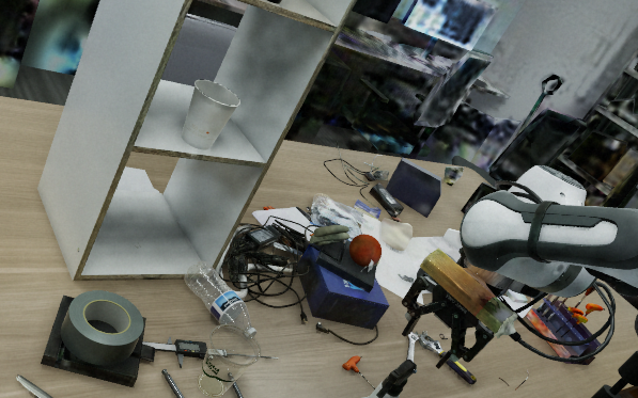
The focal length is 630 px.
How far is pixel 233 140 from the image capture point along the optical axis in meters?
1.256

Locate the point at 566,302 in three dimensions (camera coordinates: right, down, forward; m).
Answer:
(0.882, 0.369, 2.280)

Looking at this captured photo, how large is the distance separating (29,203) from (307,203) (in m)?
0.860

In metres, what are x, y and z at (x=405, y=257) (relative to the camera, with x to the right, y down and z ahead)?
(0.265, 0.181, 1.940)

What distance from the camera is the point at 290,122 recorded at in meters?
1.206

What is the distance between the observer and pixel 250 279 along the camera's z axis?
4.670 feet

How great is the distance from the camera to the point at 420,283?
985 millimetres

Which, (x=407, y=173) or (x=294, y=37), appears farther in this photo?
(x=407, y=173)

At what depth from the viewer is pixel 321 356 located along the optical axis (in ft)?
4.421

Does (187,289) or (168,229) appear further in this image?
(168,229)

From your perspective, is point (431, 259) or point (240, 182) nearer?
point (431, 259)

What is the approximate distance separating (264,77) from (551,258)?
29.50 inches

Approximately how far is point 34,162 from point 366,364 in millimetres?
888

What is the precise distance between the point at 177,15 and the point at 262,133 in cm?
36.5

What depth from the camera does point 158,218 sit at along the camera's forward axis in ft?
4.746

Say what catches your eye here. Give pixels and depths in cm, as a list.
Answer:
- clear plastic cup (228, 363): 104.2 cm
- dark grey tape roll (120, 318): 107.5 cm
- water bottle (208, 292): 126.4 cm
- dark blue case (424, 194): 227.8 cm

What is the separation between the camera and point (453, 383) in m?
1.511

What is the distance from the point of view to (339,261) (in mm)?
1527
